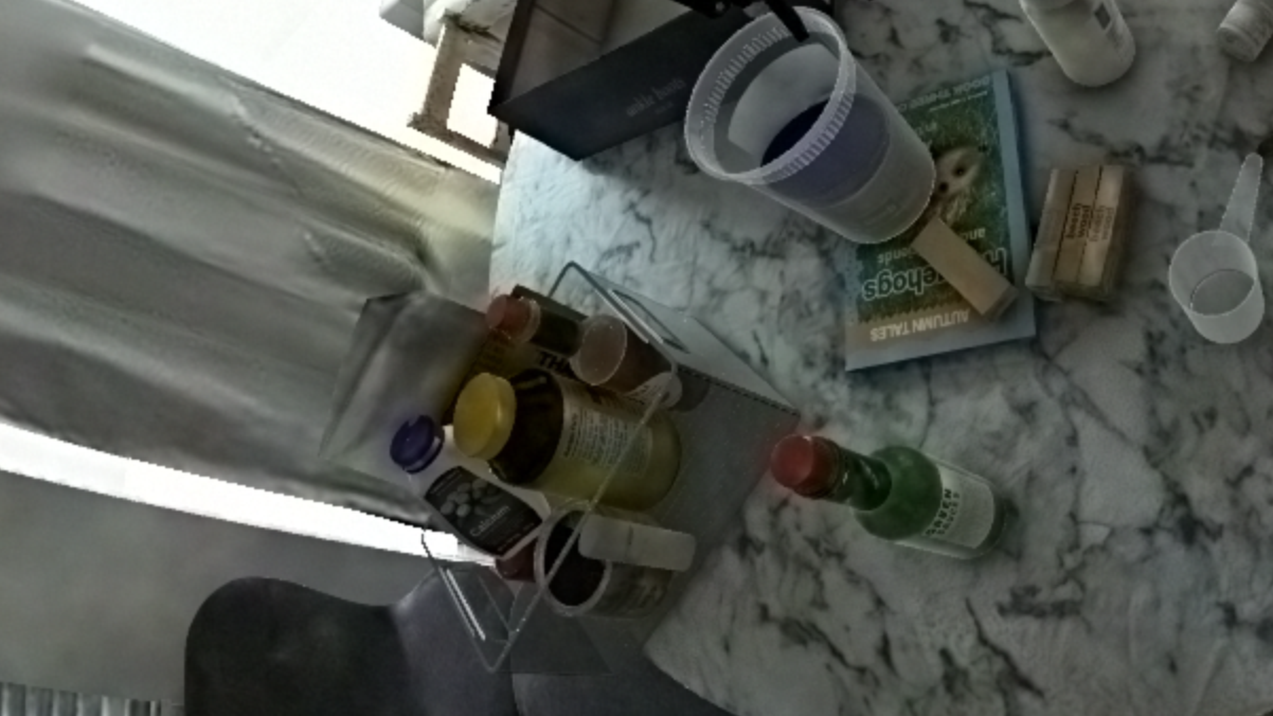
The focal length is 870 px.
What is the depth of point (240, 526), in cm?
140.8
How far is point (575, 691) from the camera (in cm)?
109.3
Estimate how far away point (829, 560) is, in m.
0.547
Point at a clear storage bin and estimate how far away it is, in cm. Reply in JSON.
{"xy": [676, 479], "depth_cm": 54.5}
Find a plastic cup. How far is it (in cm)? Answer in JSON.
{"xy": [856, 187], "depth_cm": 50.0}
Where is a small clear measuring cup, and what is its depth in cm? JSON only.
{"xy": [1223, 257], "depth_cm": 41.3}
